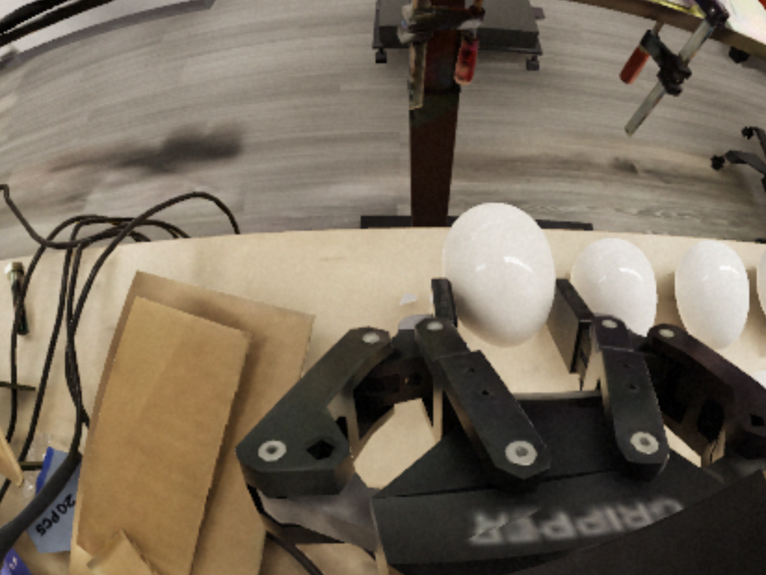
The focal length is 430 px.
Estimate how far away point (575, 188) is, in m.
1.291
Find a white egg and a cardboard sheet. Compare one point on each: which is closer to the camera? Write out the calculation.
White egg: at (495, 237), depth ~ 15.0 cm
Cardboard sheet: at (171, 386), depth ~ 17.3 cm
Compare the depths: 15.0 < 17.3
Closer: white egg
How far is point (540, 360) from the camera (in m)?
0.216
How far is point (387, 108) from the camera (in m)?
1.353
